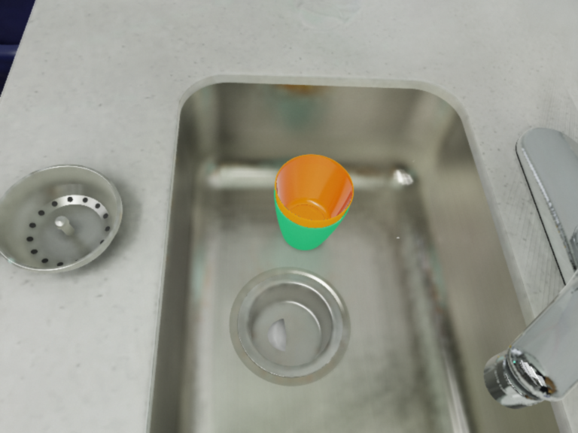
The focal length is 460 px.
What would you say the width of the orange cup near (317, 177) is? Measure in centimetres. Just the number.
7.9

Where along the depth axis is the orange cup near (317, 177), counting from the camera? Measure in centimetres. Just the number.
49.4

The orange cup near (317, 177) is how far from the sink strainer near (47, 216)? Measure in centimetres. Just the number.
26.2

